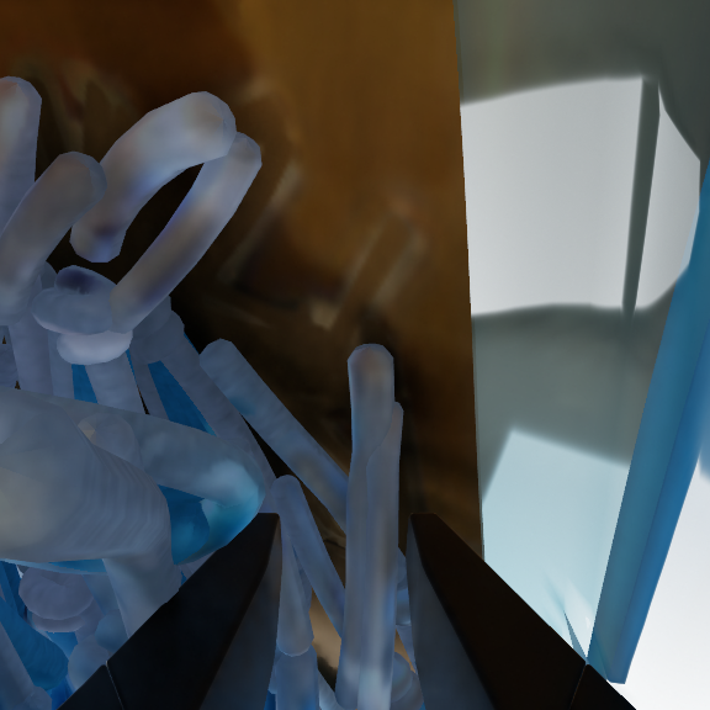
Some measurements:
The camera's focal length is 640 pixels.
I need to center on the point at (x=436, y=461). Shift left or right?
Right
lateral delta fingertips to the point at (x=270, y=170)
Use cm.
Left 0.9 cm
How deep is the point at (x=270, y=170) relative to the fingertips, in the gripper's pointing direction? Use cm.
1.0 cm
What's the remaining forward stroke to the point at (x=436, y=461)? Use cm.
1.0 cm
According to the camera on the gripper, do we move up or down to point at the point at (x=270, y=170)?
Up
